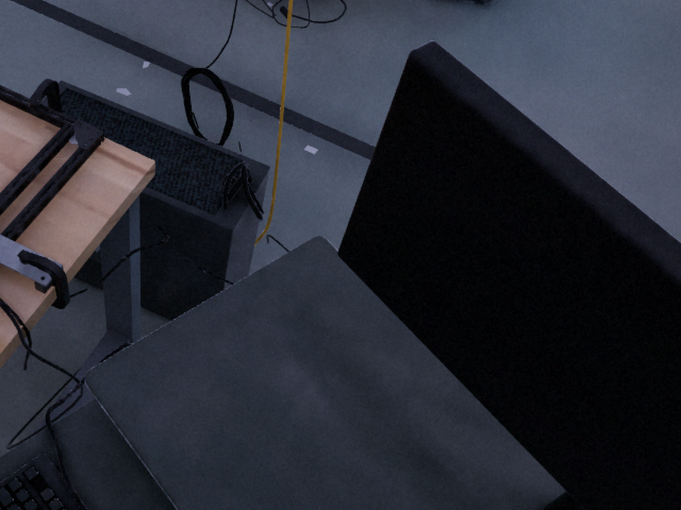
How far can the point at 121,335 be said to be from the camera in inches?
73.07

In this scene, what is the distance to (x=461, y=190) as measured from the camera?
778 mm

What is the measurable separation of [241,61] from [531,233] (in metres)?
2.361

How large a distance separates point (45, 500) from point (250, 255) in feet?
4.127

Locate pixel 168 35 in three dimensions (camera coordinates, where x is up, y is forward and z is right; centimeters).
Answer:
(85.0, 291.2, -66.7)

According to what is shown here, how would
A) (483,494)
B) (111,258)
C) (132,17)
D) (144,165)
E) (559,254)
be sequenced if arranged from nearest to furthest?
1. (559,254)
2. (483,494)
3. (144,165)
4. (111,258)
5. (132,17)

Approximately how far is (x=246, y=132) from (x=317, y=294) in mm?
1631

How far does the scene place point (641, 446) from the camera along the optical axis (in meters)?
0.757

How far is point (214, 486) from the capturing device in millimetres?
960

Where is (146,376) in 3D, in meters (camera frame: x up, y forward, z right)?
(-0.170, 1.029, -0.271)

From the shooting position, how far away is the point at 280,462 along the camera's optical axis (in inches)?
39.34

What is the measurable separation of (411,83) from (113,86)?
2.171m

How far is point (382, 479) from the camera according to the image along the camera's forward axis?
101.8 cm

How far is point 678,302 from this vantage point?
65.1 centimetres

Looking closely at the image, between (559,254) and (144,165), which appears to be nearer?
(559,254)

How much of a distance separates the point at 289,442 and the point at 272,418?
0.042 metres

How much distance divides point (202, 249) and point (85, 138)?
513 mm

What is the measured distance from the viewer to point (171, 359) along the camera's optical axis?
3.454ft

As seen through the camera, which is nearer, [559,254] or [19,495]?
[559,254]

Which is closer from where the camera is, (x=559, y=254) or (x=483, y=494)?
(x=559, y=254)

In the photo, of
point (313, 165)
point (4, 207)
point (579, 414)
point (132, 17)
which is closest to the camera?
point (579, 414)

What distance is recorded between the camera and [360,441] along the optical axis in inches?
41.08

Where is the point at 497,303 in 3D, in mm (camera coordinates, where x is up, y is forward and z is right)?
(-52, 815, 165)
